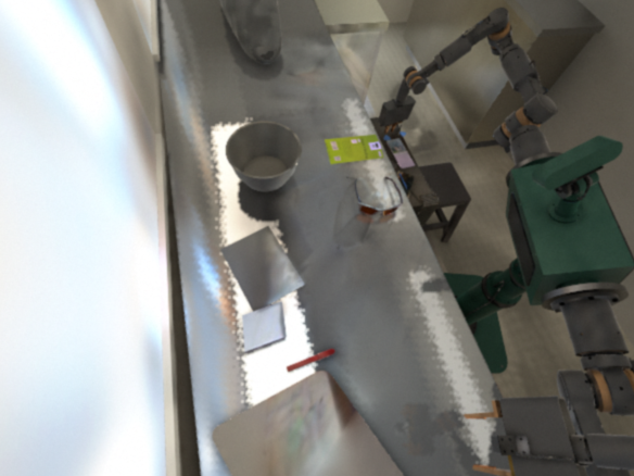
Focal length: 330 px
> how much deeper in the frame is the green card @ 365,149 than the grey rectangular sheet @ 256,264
Approximately 9 in
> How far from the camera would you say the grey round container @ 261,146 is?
Approximately 43 in
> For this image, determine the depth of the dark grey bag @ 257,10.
Approximately 51 in
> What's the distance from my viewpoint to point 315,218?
Approximately 41 in
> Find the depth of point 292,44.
Approximately 57 in
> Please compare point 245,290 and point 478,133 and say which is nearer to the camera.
Point 245,290
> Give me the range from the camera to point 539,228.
Approximately 32 in
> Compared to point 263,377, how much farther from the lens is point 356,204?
Approximately 10 in
